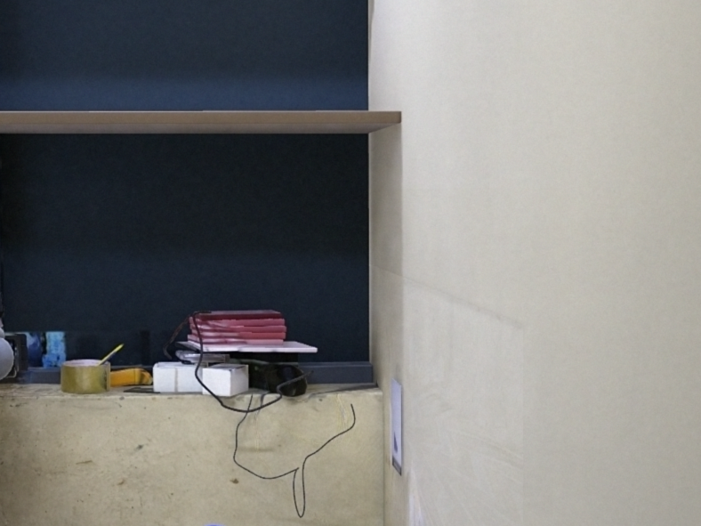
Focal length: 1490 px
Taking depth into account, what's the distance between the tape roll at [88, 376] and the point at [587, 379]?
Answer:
1.51 m
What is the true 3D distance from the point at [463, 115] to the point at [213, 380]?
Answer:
0.94 m
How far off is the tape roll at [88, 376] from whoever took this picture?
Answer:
2.65 m
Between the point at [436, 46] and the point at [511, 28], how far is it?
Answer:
0.48 m
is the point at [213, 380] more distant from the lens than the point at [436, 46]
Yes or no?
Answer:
yes
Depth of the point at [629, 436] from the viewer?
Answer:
1.18 m
